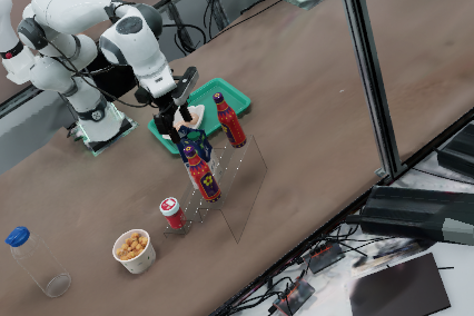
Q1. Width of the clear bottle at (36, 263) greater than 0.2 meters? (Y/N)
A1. N.

